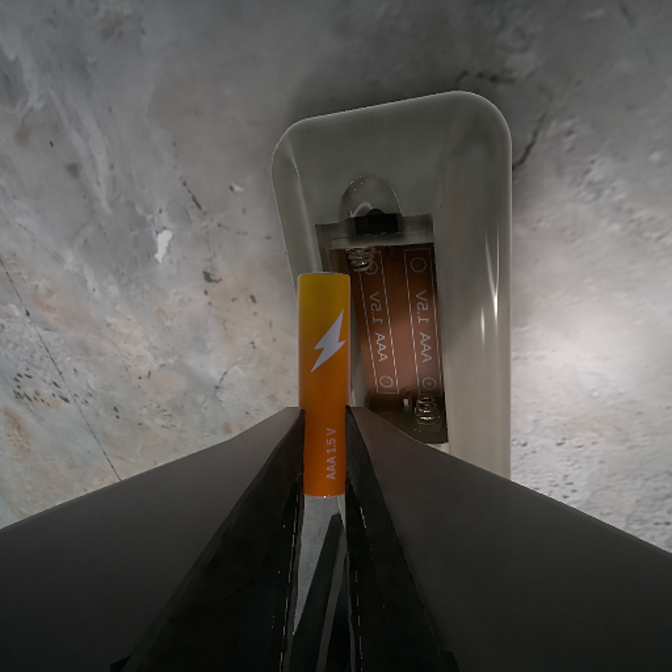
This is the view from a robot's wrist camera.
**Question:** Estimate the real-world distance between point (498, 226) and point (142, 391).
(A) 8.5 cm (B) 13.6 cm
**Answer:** (B)

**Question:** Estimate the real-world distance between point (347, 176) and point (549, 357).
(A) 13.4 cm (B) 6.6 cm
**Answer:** (B)

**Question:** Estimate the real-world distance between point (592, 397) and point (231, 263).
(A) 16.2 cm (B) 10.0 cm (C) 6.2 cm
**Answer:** (B)

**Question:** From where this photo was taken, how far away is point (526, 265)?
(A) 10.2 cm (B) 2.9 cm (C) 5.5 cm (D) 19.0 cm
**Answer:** (A)

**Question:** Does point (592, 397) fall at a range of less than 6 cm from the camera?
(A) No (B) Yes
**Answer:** (A)

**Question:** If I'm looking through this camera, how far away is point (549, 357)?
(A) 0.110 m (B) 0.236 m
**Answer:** (A)

